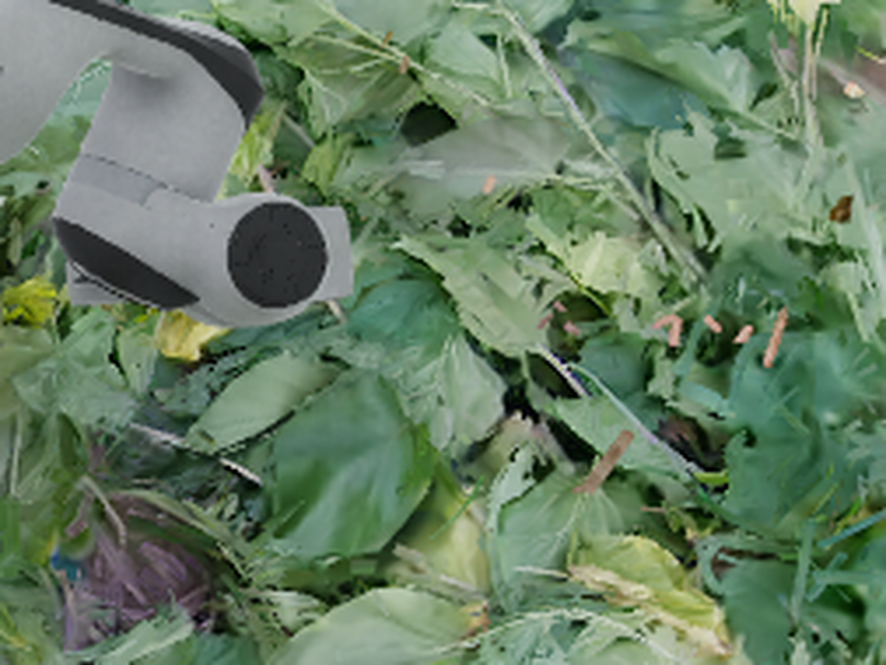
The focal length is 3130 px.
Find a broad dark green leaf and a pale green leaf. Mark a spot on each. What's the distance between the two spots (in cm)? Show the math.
Broad dark green leaf: at (337, 425), depth ≈ 221.7 cm
Pale green leaf: at (341, 628), depth ≈ 211.5 cm
Gap across the image ≈ 12.0 cm
Depth gap = 221.7 - 211.5 = 10.2 cm
Distance = sqrt(gap across the image^2 + depth gap^2) = sqrt(12.0^2 + 10.2^2) = 15.7 cm
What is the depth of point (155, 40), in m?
1.99
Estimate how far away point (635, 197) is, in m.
2.31
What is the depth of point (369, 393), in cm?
222.1
